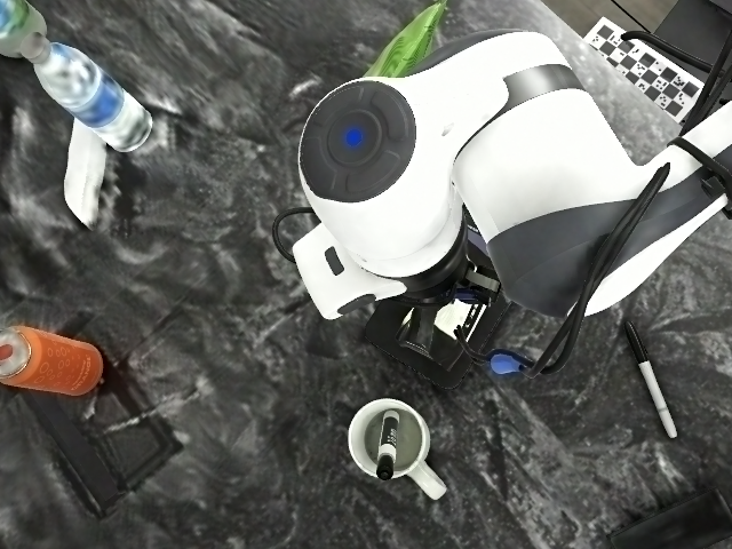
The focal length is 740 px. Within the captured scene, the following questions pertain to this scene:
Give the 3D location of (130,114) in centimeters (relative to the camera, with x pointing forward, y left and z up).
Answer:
(95.3, 30.3, 20.6)

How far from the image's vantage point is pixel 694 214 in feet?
1.28

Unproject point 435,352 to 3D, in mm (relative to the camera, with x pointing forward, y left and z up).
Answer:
(753, -70, -80)

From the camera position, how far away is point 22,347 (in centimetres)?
78.7

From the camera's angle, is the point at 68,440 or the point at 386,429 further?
the point at 68,440

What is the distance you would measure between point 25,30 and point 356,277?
0.75m

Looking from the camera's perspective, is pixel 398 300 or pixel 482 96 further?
pixel 398 300

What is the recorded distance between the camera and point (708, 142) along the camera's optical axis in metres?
0.38

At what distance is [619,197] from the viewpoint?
1.280 ft

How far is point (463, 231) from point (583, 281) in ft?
0.47

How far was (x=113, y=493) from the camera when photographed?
2.930ft

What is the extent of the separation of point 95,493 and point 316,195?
2.126 feet

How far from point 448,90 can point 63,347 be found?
2.006 feet

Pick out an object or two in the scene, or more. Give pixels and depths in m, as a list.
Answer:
- marker (662, 406): 0.817 m
- water bottle (113, 103): 0.917 m
- orange can (50, 361): 0.811 m

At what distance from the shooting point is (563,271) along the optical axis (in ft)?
1.29

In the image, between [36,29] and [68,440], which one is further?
[36,29]

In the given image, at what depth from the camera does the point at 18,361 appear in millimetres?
783

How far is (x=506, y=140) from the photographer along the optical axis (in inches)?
16.21
